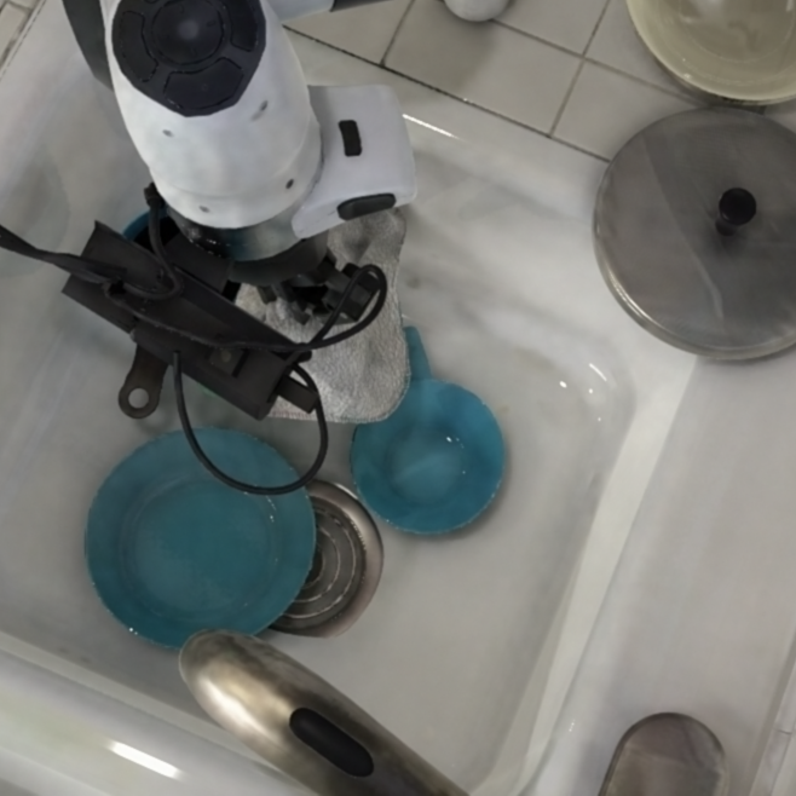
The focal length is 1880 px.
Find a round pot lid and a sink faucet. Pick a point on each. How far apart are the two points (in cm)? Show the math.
Round pot lid: pixel (675, 231), depth ≈ 109.6 cm
Sink faucet: pixel (306, 715), depth ≈ 81.0 cm
Gap in the image plane ≈ 27.8 cm
Depth gap = 109.6 - 81.0 = 28.6 cm
Straight-line distance = √(gap in the image plane² + depth gap²) = √(27.8² + 28.6²) = 39.9 cm
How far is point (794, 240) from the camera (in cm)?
110.0
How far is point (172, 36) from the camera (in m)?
0.834
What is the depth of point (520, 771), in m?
1.068
